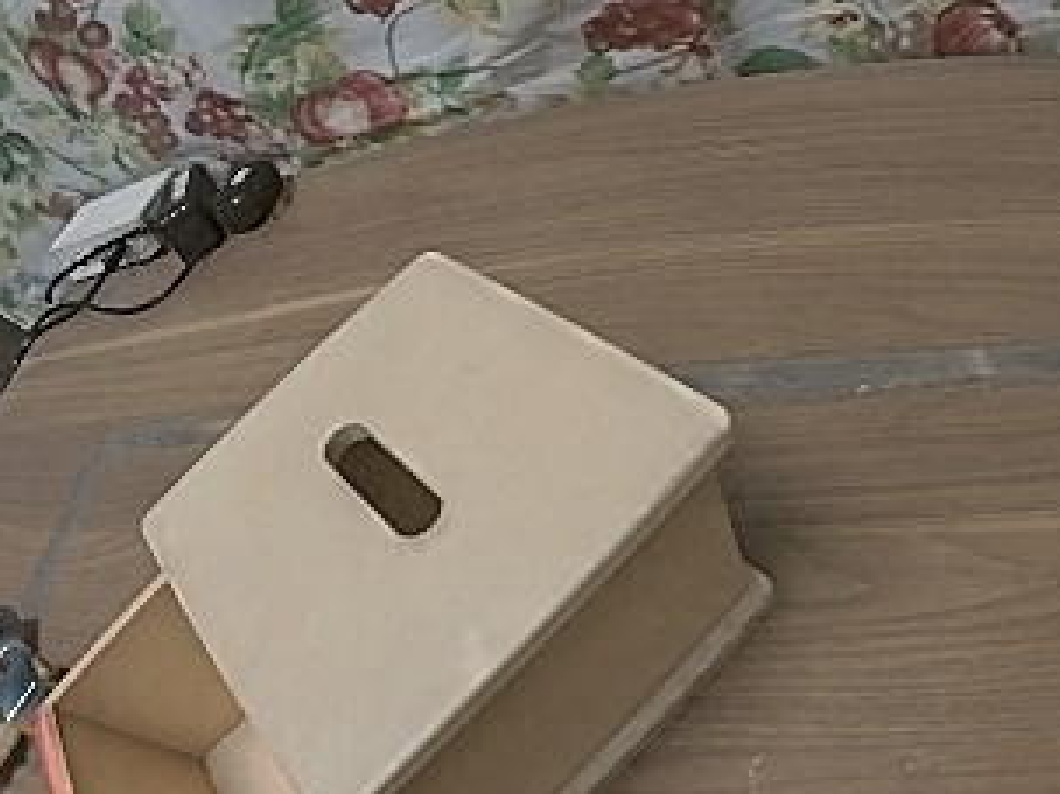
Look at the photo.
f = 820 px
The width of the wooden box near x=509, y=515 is one hundred forty-nine millimetres.
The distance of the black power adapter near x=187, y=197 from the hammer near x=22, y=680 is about three hundred eighty-one millimetres.
